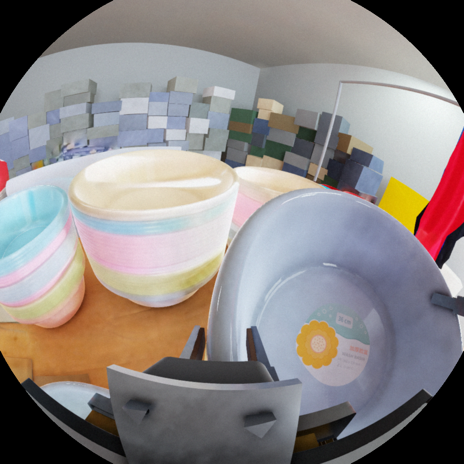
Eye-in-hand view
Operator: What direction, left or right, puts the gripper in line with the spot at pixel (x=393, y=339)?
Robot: right
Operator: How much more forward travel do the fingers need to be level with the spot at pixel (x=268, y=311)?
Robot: 10.9 cm
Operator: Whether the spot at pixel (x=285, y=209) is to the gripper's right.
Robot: yes
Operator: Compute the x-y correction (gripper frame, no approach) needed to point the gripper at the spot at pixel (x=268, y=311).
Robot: right: 5.2 cm; down: 3.6 cm
